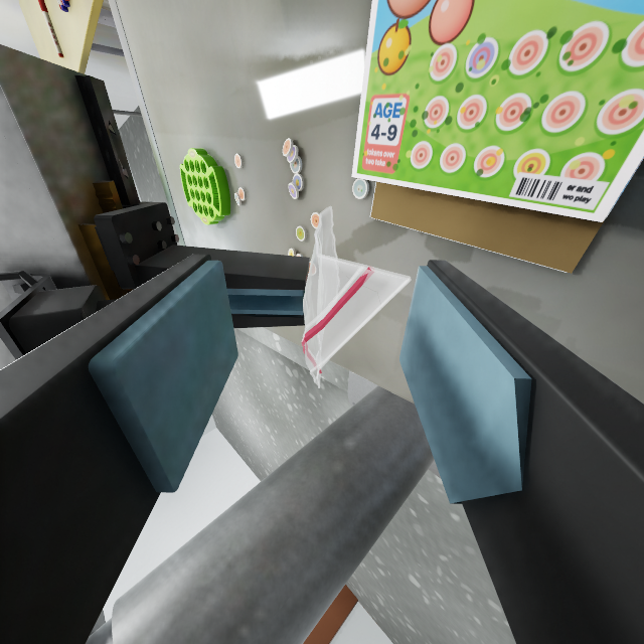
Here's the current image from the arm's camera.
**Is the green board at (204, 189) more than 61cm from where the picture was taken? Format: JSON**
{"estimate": false}

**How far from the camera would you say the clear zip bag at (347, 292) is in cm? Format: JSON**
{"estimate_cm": 7.0}

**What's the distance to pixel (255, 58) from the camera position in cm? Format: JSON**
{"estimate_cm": 28.5}

